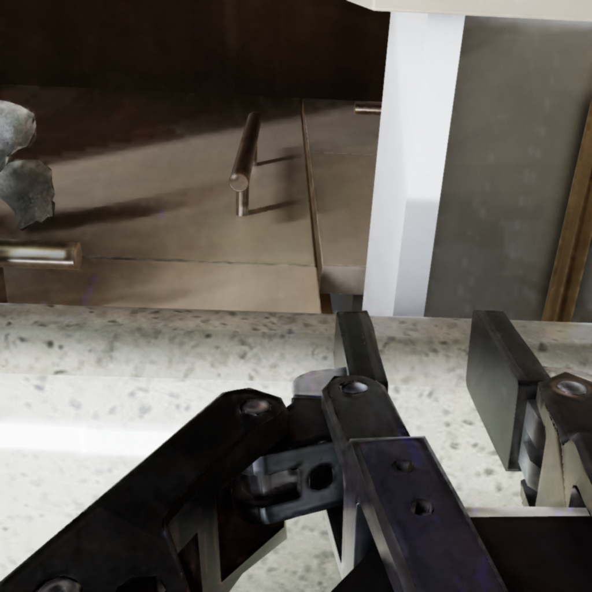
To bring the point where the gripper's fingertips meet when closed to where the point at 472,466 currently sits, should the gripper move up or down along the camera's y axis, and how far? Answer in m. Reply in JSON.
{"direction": "down", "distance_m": 0.045}

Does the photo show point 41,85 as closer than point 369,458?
No

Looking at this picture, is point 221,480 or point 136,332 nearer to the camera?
point 221,480

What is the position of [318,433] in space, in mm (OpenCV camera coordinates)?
(4, 24, 123)

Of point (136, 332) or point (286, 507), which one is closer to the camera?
point (286, 507)

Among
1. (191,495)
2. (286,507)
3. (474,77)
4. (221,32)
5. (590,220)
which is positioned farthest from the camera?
(221,32)

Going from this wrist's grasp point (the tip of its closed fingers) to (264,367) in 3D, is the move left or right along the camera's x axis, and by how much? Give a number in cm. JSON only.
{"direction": "left", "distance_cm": 4.0}

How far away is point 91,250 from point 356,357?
27.5 cm

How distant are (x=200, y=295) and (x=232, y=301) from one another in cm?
1.7

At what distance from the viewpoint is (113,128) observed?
684 millimetres

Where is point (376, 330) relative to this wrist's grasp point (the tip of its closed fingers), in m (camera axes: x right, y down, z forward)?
(-0.004, -0.001, 0.052)

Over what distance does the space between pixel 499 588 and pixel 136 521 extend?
0.153ft

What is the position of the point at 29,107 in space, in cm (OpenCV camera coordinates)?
(-29.6, -21.0, 76.6)

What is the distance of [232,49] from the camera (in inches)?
38.88

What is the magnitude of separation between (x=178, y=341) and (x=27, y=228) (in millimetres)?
238

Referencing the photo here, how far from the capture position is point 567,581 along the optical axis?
86 millimetres

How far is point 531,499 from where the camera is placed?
13.2 centimetres

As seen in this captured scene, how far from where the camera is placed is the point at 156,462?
104 millimetres

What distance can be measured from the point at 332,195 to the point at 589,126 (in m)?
0.22

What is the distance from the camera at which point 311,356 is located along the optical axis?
218 mm

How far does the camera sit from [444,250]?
1.108 feet

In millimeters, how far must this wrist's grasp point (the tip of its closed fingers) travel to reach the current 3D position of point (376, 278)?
143

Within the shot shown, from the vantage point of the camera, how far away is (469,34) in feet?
0.97

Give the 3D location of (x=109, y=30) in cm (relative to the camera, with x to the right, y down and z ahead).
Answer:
(-26.4, -37.6, 97.5)

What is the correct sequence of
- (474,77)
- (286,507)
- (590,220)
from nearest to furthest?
(286,507) < (474,77) < (590,220)

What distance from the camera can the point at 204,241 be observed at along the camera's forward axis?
406 mm

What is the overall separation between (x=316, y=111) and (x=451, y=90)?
0.61 m
